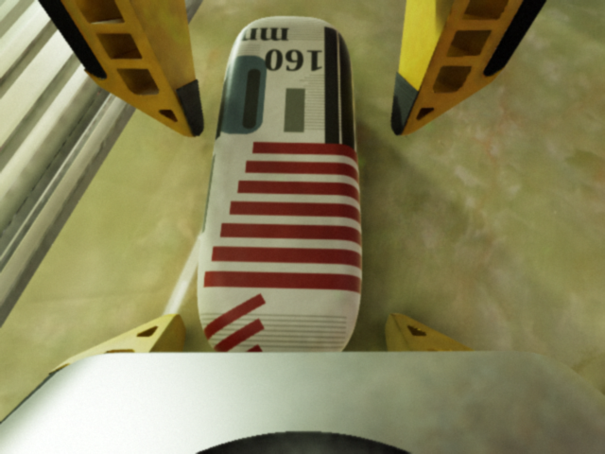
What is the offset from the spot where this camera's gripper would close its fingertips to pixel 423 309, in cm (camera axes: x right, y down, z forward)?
(6.0, -0.2, 0.9)

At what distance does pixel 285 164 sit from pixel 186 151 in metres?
0.076

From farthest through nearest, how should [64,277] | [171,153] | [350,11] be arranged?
[350,11]
[171,153]
[64,277]

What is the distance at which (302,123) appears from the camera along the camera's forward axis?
0.381 feet

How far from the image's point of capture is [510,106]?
169 mm

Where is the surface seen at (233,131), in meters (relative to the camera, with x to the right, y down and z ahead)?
(-0.027, -0.036, 0.115)

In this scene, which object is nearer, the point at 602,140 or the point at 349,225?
the point at 349,225

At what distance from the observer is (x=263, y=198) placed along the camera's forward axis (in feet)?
0.345

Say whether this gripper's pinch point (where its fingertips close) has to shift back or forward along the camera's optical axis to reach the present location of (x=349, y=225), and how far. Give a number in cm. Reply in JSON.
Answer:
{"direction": "back", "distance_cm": 2.0}

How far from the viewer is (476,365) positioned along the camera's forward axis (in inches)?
0.76

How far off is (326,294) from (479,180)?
111 mm

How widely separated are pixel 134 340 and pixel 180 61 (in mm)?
104

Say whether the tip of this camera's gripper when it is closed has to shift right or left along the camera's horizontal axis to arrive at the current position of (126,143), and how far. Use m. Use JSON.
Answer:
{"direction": "left", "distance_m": 0.087}

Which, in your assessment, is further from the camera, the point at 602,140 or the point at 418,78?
the point at 602,140

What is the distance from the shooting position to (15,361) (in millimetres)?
124

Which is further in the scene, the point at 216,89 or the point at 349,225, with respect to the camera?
the point at 216,89

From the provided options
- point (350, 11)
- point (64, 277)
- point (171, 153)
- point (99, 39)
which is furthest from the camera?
point (350, 11)

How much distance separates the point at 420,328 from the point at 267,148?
87mm

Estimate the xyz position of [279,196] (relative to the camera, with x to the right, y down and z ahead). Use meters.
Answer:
(-0.008, -0.011, 0.106)

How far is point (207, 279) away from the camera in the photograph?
0.317 feet

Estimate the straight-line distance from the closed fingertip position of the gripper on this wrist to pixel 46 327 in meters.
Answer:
0.103

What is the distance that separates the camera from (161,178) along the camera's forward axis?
0.503 ft

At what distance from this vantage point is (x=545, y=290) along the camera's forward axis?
0.134m

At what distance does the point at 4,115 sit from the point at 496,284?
0.273 metres

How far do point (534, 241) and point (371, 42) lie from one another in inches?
5.74

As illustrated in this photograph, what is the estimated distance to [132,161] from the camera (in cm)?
15.7

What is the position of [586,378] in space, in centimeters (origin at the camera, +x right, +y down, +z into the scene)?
(11.6, 6.2, 12.2)
